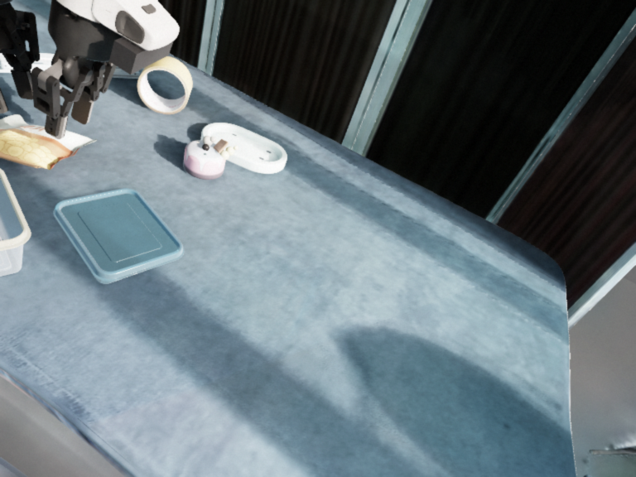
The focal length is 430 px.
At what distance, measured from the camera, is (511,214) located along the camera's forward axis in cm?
116.3

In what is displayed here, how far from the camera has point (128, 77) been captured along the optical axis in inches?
33.69

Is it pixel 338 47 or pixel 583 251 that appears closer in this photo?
pixel 583 251

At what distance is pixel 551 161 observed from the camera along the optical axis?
105.9cm

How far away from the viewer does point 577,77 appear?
0.983 metres

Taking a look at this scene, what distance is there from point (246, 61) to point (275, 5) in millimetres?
165

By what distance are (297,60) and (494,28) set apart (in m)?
0.436

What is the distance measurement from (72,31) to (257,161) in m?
0.334

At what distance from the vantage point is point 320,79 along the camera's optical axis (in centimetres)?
100.3

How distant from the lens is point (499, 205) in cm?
121.3

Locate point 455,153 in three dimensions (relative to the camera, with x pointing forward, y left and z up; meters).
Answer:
(1.075, -0.347, 0.214)

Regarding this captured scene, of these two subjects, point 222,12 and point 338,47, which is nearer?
point 338,47

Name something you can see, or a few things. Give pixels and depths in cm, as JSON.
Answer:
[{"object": "teal lid", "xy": [141, 237], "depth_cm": 54.2}, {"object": "yellow tape roll", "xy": [183, 71], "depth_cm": 77.9}]

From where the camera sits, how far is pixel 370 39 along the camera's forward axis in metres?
0.896

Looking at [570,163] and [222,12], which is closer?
[570,163]

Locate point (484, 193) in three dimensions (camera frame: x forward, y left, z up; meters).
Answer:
(1.179, -0.458, 0.125)

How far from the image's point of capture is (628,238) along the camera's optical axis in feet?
2.320

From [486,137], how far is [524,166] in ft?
0.530
